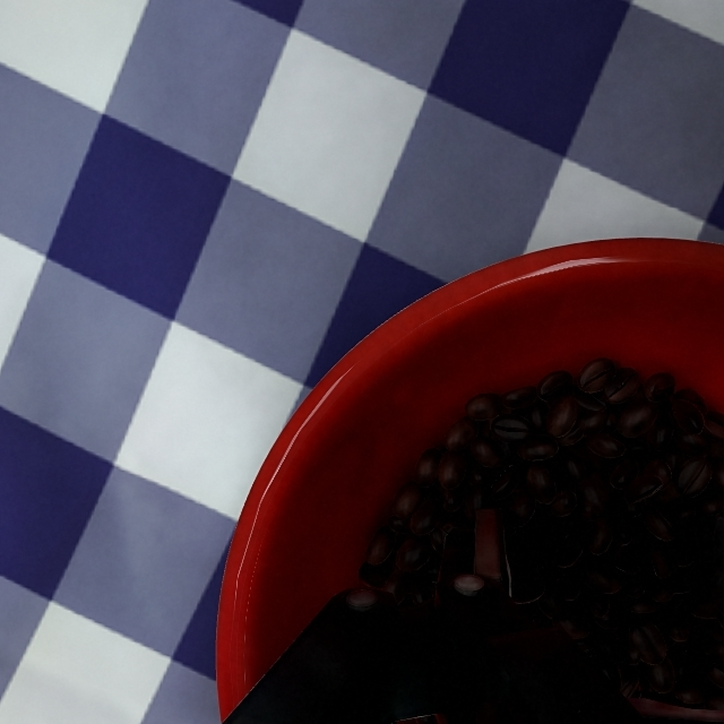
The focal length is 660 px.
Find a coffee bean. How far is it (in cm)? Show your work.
Pixel: (647, 632)
Endpoints: (633, 622), (662, 661)
Size in the image = sqrt((662 - 633)^2 + (661 - 622)^2) = 49 px
True size ≈ 1.1 cm
Depth = focal length * true size / size in the image = 660 * 1.1 / 49 = 14.8 cm
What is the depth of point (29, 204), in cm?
18.5
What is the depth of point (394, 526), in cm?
16.3
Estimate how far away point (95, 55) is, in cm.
18.3
